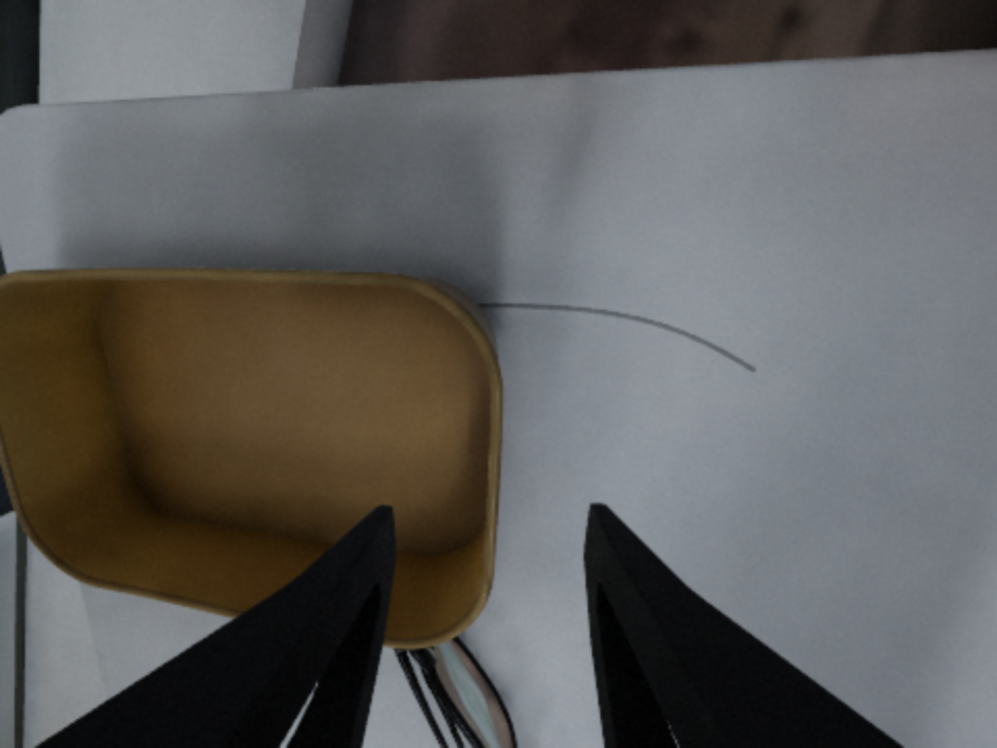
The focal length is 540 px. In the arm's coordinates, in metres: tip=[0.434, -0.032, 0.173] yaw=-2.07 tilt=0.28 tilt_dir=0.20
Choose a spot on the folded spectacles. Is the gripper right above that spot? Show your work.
Folded spectacles: at (462, 690)
Spot straight below the gripper: (536, 409)
Gap right in the picture ≈ -0.020 m
Gap up in the picture ≈ -0.101 m
Picture right, in the arm's axes = (cos(yaw), sin(yaw)) = (cos(-2.07), sin(-2.07)) = (-0.479, -0.878)
Picture up, in the arm's axes = (-sin(yaw), cos(yaw)) = (0.878, -0.479)
Move = gap right × picture right + gap up × picture up = -0.020 × (-0.479, -0.878) + (-0.101) × (0.878, -0.479) = (-0.079, 0.066) m
Goal = tip + move = (0.434, -0.032) + (-0.079, 0.066) = (0.355, 0.034) m
Distance to move = √((-0.079)² + 0.066²) = 0.103 m
Lined up (within 0.02 m)? 0.103 ≥ 0.02, so no
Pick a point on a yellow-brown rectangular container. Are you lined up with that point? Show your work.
Yellow-brown rectangular container: at (397, 393)
Spot straight below the gripper: (536, 409)
Gap right in the picture ≈ -0.048 m
Gap up in the picture ≈ 0.004 m
Picture right, in the arm's axes = (cos(yaw), sin(yaw)) = (cos(-2.07), sin(-2.07)) = (-0.479, -0.878)
Picture up, in the arm's axes = (-sin(yaw), cos(yaw)) = (0.878, -0.479)
Move = gap right × picture right + gap up × picture up = -0.048 × (-0.479, -0.878) + 0.004 × (0.878, -0.479) = (0.027, 0.040) m
Goal = tip + move = (0.434, -0.032) + (0.027, 0.040) = (0.461, 0.008) m
Distance to move = √(0.027² + 0.040²) = 0.048 m
Lined up (within 0.02 m)? 0.048 ≥ 0.02, so no
